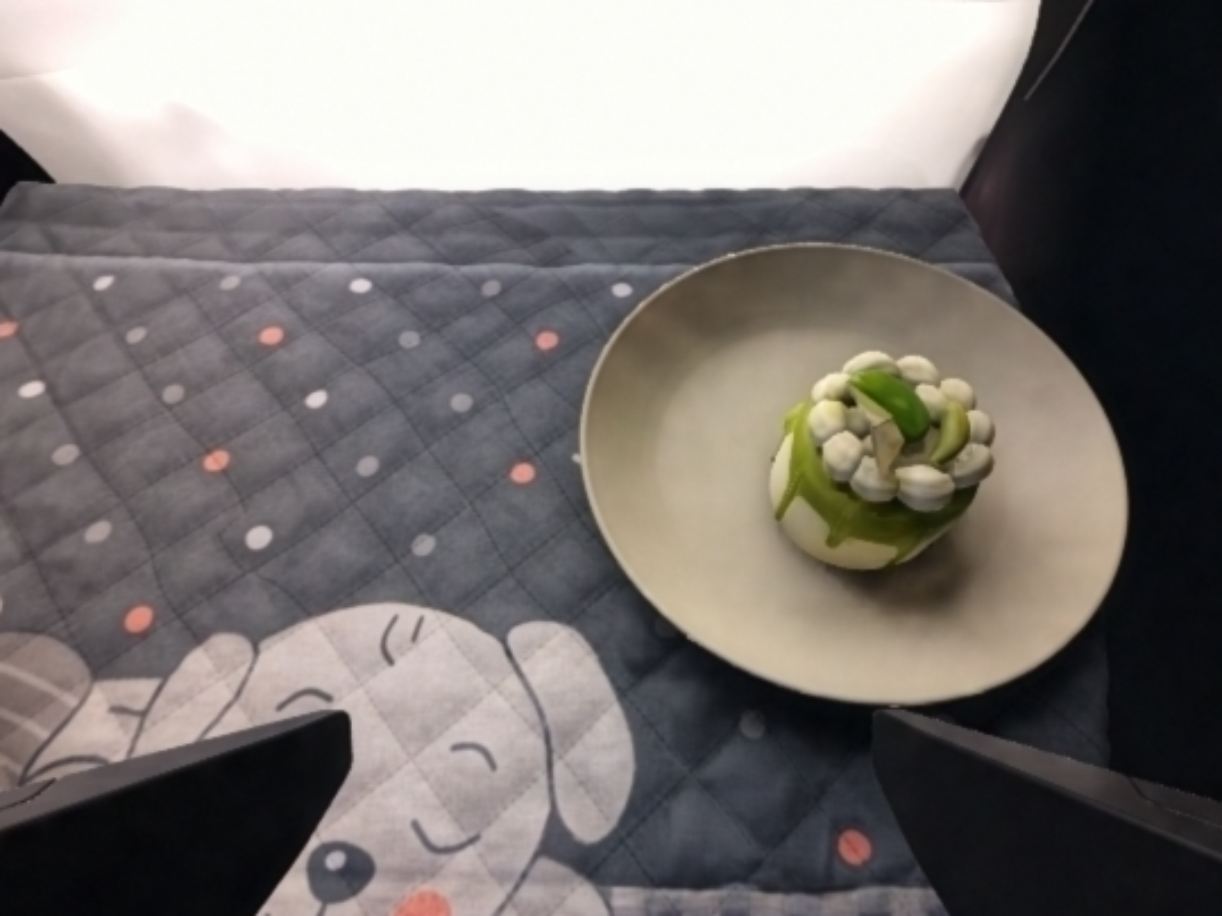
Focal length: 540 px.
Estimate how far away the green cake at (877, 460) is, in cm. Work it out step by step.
Physical size ≈ 6.1 cm
Edges: (809, 396), (949, 527)
Size in pixels = √((949 − 809)² + (527 − 396)²) = 192 px
Depth = focal length × physical size ÷ size in pixels = 540 × 6.1 ÷ 192 = 17.2 cm
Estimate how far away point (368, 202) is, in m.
0.294
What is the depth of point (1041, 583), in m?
0.190
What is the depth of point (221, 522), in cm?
21.8
